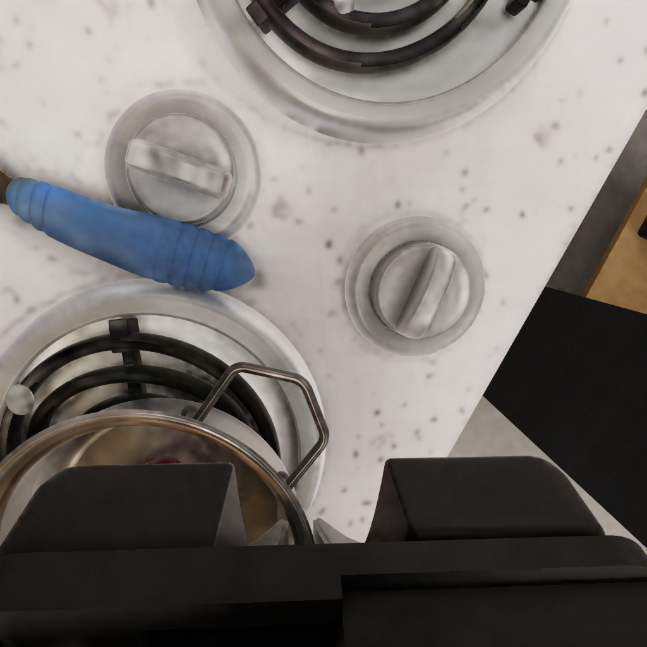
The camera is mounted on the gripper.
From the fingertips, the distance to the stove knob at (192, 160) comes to 0.124 metres.
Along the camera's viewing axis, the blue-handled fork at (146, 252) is 0.153 metres out.
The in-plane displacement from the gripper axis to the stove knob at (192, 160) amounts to 0.031 metres left and 0.110 metres up.
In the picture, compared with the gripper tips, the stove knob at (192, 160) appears higher.
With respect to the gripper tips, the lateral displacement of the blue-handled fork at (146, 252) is 0.048 metres left.
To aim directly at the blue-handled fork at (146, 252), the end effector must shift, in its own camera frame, up.
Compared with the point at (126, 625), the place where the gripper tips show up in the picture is higher.
